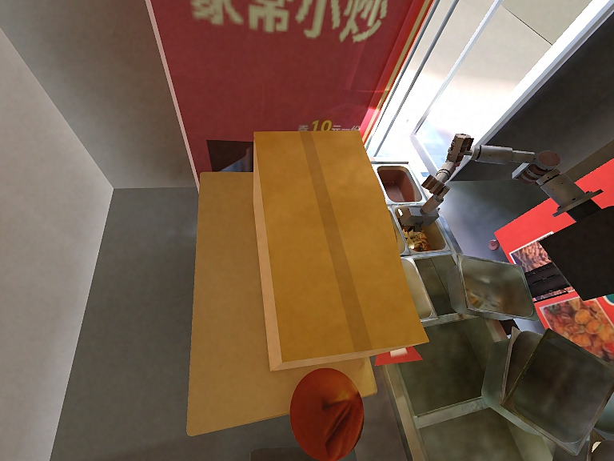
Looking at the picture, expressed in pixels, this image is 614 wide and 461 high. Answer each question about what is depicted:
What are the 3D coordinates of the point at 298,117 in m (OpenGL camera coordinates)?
(-0.046, 0.624, -1.402)

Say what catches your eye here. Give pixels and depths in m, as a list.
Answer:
- empty metal trays [495, 369]: 1.041 m
- brown cardboard box [355, 279]: 0.750 m
- steel tray [474, 282]: 1.321 m

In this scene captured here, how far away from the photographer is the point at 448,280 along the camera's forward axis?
4.214 feet

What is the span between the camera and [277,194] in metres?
0.860

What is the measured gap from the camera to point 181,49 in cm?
103.9

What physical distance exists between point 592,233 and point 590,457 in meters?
0.788

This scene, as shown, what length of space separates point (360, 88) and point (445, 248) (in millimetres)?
979

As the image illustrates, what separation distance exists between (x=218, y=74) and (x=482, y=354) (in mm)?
1826

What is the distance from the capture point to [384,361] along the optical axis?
0.924 m

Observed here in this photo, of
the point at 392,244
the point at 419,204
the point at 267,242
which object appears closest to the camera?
the point at 267,242

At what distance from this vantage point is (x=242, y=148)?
152.6 cm

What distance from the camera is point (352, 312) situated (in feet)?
2.289

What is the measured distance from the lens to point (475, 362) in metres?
1.273

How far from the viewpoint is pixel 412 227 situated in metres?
1.251

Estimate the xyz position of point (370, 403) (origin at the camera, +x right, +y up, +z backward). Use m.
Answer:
(0.302, -0.824, -1.210)

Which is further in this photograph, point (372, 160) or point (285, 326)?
point (372, 160)

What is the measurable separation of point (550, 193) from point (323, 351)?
124.0 centimetres

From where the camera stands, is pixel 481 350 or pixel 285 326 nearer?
pixel 285 326
